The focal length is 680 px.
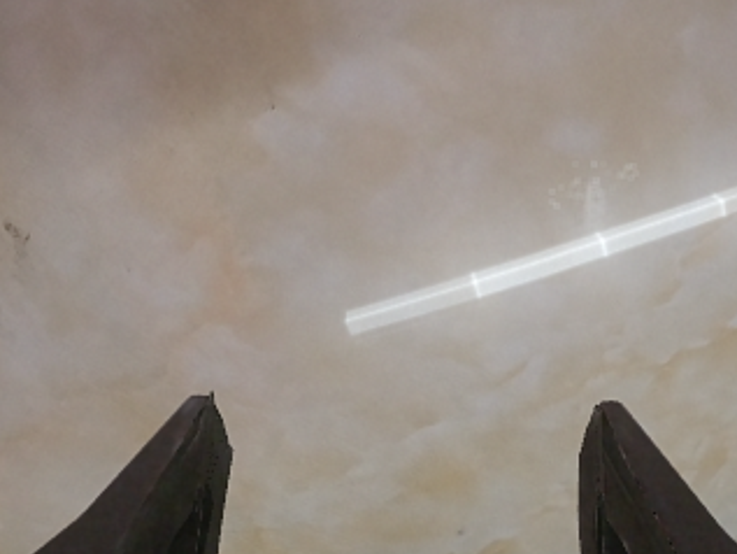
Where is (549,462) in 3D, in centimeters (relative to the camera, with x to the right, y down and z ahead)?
(6.7, 6.9, 23.9)

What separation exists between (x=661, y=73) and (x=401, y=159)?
0.080 meters

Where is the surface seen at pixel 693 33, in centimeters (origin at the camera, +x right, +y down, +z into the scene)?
(9.3, -6.8, 16.9)

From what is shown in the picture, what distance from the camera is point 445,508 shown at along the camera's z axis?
0.819 feet

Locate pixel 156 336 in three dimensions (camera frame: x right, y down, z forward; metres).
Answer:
(-0.070, 0.020, 0.216)

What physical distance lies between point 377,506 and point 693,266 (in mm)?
144

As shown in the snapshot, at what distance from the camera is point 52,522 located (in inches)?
10.36

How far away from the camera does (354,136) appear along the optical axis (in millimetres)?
185

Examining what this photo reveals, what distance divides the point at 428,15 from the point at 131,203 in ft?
0.338

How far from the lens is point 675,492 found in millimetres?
77

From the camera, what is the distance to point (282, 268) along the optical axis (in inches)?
8.04

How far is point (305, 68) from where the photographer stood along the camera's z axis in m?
0.177

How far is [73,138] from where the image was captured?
0.611 feet

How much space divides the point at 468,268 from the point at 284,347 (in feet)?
0.210

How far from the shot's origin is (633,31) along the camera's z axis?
0.556 feet

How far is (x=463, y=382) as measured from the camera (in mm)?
222

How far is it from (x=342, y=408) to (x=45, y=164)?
0.412 feet
